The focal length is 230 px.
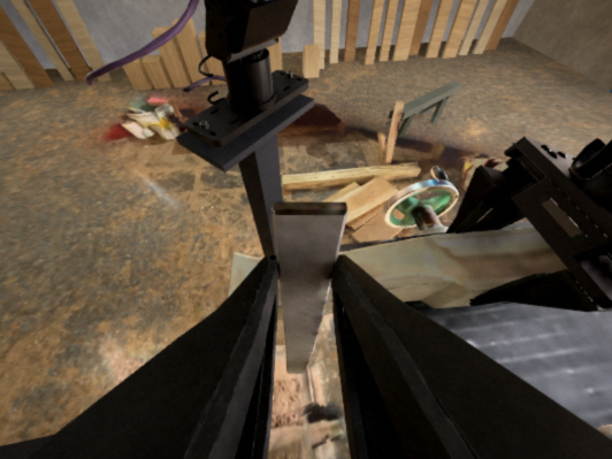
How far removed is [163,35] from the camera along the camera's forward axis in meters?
0.18

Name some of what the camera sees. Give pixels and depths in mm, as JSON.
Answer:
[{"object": "leaning lath", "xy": [392, 132], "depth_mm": 1480}, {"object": "round handwheel", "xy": [399, 200], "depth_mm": 551}, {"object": "long pale wood plank", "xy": [307, 182], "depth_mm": 1461}, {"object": "long grey metal bar", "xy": [306, 274], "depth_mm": 85}]

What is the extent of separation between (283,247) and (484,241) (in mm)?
195

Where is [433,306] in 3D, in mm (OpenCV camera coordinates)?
(113, 69, 218)

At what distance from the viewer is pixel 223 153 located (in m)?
0.31

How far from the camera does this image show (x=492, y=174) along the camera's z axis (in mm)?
167

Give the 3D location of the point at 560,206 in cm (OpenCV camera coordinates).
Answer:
(13.7, -1.3, 13.1)

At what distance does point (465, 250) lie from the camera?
19.0 cm

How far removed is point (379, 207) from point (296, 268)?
141.2 cm

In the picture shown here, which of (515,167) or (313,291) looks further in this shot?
(515,167)

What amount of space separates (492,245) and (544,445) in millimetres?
208

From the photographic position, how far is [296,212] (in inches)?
2.40

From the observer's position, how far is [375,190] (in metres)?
1.43

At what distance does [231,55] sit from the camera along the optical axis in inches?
9.65

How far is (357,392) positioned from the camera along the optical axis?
66 mm

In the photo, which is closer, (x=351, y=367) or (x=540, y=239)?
(x=351, y=367)

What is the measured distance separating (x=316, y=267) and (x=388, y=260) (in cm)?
11.8

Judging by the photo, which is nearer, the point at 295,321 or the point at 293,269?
the point at 293,269
